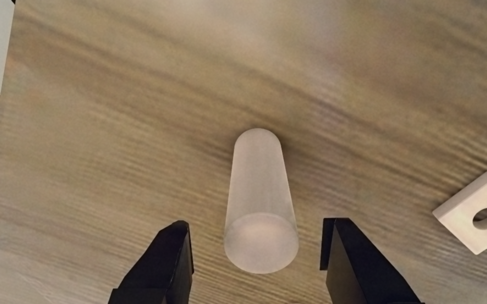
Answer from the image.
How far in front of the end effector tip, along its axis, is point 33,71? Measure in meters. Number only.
0.094
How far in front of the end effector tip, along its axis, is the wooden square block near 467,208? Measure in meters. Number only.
0.078
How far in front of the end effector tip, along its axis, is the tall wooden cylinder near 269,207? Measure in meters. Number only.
0.006
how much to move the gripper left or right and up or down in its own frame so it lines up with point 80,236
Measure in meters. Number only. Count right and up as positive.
-0.123, -0.072
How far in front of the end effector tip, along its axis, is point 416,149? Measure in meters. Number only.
0.089
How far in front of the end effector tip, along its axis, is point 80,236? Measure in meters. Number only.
0.093
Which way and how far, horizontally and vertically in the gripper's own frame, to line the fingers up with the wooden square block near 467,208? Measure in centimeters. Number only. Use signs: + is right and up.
13.5, -3.7
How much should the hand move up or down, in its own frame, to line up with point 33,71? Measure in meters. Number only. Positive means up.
0.046
